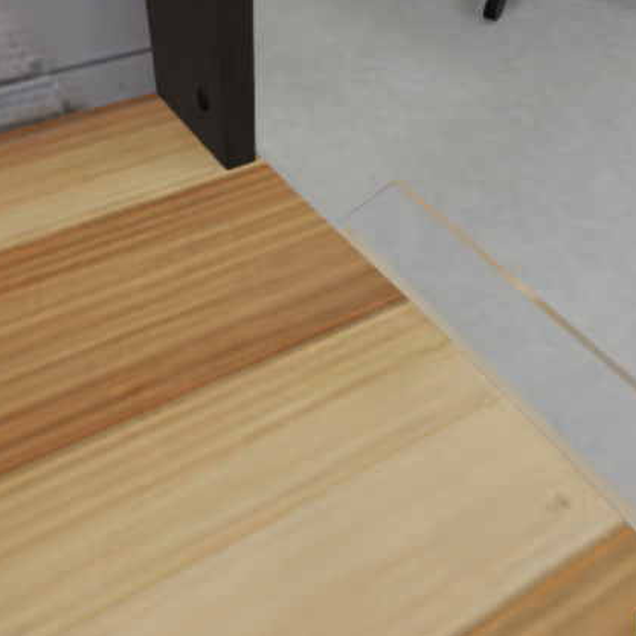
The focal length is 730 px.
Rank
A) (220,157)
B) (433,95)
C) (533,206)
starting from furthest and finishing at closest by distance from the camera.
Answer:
(433,95) → (533,206) → (220,157)

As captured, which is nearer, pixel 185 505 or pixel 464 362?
pixel 185 505

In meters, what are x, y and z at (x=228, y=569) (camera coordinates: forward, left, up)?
(0.117, 0.015, -0.040)

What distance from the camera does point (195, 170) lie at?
0.625 ft

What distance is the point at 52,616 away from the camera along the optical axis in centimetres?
11.0

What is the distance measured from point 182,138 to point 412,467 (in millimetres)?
116

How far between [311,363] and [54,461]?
0.171 ft

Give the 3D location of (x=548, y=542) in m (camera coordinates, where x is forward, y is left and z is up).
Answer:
(0.124, -0.038, -0.037)

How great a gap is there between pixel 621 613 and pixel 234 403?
0.073 m

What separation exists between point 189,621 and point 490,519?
52mm

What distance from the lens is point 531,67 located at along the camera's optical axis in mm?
1353

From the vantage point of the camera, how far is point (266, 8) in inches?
58.49

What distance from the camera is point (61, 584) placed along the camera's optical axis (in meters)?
0.114

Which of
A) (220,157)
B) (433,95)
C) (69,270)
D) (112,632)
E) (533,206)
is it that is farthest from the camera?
(433,95)

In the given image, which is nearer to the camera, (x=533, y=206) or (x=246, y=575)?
(x=246, y=575)

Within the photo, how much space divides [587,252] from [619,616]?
37.54 inches

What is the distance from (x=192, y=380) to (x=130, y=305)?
25 mm

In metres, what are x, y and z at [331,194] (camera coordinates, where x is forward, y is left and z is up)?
(1.069, -0.019, 0.180)

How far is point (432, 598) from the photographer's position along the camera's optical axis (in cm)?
11.6

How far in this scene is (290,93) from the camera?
1.259 m

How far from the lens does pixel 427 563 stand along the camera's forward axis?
120 mm

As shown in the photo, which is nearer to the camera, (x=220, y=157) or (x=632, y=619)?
(x=632, y=619)

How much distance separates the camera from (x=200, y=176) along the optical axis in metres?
0.189
